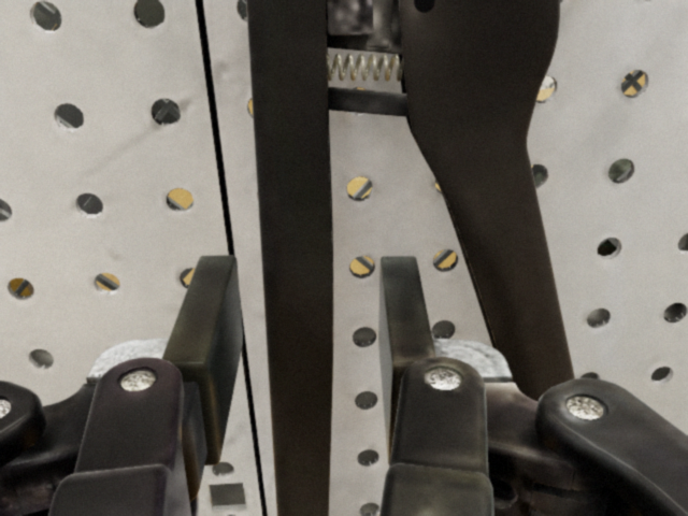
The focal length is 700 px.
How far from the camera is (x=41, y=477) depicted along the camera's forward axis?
95 millimetres

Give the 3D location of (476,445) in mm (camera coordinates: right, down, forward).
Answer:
(16, 23, 87)

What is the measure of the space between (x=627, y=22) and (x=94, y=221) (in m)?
0.15

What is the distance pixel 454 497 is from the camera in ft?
0.24

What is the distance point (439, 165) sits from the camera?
139mm

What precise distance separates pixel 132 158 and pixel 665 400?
7.64 inches

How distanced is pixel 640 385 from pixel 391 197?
0.11 meters

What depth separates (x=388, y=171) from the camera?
0.20m

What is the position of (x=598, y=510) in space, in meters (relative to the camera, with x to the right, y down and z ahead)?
(0.035, 0.035, 0.097)

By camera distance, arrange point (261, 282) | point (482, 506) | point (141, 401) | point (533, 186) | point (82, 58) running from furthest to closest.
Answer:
point (261, 282) → point (82, 58) → point (533, 186) → point (141, 401) → point (482, 506)

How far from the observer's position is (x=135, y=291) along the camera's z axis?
21.1cm

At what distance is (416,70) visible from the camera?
132mm

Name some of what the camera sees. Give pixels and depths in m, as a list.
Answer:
- black pliers (449, 94): 0.134 m

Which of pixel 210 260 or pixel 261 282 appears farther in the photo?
pixel 261 282

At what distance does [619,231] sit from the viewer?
0.21m

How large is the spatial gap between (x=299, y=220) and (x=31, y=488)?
6.9cm

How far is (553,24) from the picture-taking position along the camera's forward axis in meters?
0.13
